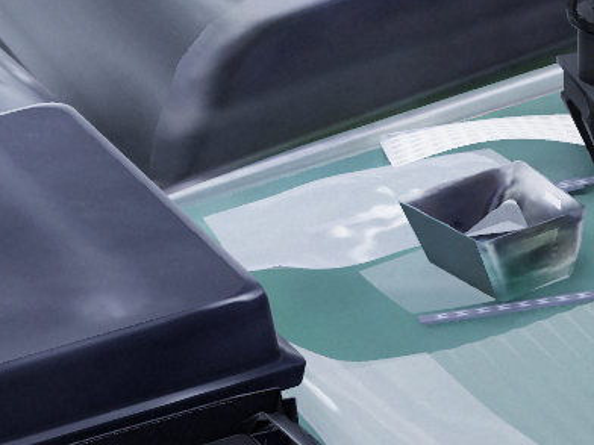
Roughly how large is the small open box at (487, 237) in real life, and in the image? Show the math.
Actual size ≈ 15.2 cm
Edge pixels: (425, 257), (584, 208)
Apparent size = √((584 − 425)² + (257 − 208)²) = 166 px
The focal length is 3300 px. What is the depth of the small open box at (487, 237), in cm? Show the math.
Distance = focal length × actual size ÷ apparent size = 3300 × 15.2 ÷ 166 = 302.2 cm
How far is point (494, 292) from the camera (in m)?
2.963
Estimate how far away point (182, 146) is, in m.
3.153
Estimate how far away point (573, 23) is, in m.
3.048
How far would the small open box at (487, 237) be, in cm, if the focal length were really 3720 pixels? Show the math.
Distance = focal length × actual size ÷ apparent size = 3720 × 15.2 ÷ 166 = 340.6 cm
